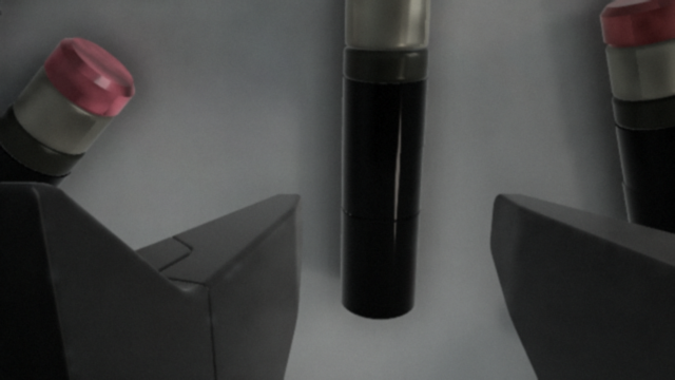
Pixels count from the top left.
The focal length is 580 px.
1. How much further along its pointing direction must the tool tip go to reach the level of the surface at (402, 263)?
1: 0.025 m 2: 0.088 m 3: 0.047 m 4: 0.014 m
1: 0.025 m
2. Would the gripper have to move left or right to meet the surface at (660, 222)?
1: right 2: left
1: right
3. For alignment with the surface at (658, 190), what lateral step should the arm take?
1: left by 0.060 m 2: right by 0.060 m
2: right by 0.060 m
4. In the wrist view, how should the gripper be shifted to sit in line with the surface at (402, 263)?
right by 0.004 m, down by 0.020 m
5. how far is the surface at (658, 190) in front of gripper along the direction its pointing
0.025 m
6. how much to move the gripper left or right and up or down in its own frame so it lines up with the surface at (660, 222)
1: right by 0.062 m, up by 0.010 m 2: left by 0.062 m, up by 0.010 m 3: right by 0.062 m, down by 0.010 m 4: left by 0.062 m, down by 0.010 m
3: right by 0.062 m, down by 0.010 m
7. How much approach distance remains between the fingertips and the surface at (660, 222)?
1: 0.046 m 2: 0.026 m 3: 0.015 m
2: 0.026 m
